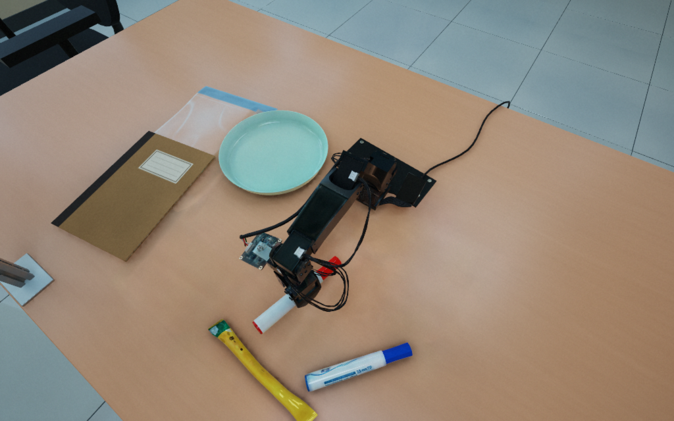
Operator: the light turquoise plate at 270,164 how wide
Give it in cm. Tell me briefly.
Robot: About 18.3 centimeters across.
Operator: Range to the red capped pen at 285,305, in cm? Answer in a sentence.
Robot: The depth is 36.2 centimeters.
Operator: please estimate depth for the light turquoise plate at 270,164
Give it in cm. Tell me briefly.
Robot: Maybe 52.3 centimeters.
